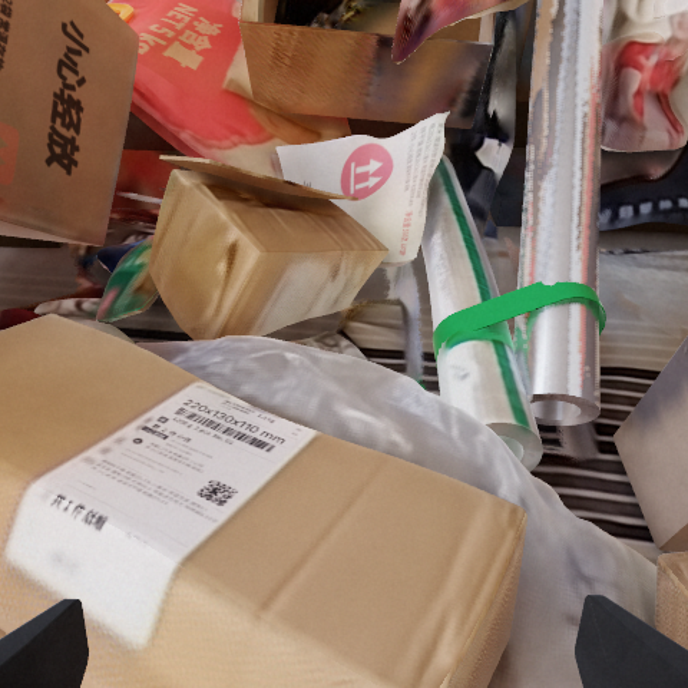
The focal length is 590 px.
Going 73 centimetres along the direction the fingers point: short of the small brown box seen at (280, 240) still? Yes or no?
no

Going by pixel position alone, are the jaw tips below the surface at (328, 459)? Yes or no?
yes

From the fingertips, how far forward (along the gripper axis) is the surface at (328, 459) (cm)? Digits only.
15.3

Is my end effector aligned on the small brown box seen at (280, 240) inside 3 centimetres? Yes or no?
no

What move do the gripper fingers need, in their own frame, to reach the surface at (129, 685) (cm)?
left by 7.3, down by 9.8, forward by 7.1

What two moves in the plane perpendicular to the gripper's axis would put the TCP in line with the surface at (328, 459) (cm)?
left by 0.5, down by 5.7

